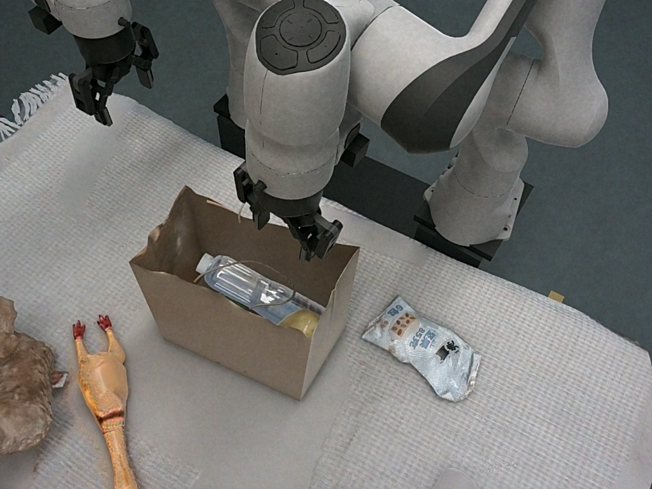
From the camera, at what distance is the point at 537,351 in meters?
1.075

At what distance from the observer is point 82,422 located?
976 millimetres

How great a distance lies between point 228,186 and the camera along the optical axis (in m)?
1.228

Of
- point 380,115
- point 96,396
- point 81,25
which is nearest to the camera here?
point 380,115

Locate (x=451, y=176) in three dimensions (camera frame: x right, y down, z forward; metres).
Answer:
(0.228, -0.125, 1.108)

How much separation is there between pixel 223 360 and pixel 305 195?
50.3cm

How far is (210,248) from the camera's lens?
40.74 inches

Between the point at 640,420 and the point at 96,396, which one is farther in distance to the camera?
the point at 640,420

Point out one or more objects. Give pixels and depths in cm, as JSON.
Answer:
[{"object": "brown paper bag", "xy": [184, 234], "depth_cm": 95.4}, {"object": "orange rubber chicken", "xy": [100, 369], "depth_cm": 95.9}, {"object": "snack packet", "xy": [432, 358], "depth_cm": 103.4}]

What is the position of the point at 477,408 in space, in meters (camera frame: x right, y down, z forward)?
(0.254, 0.275, 1.017)

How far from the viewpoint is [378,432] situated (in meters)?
0.989

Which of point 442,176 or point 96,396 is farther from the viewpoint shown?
point 442,176

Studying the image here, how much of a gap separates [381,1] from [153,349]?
73.7cm

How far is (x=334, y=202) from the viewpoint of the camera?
1220mm

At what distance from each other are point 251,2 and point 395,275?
0.544 meters

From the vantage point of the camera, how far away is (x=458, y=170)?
1.060 metres

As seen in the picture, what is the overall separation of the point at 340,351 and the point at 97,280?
46.1 cm

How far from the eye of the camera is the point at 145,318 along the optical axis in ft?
3.522
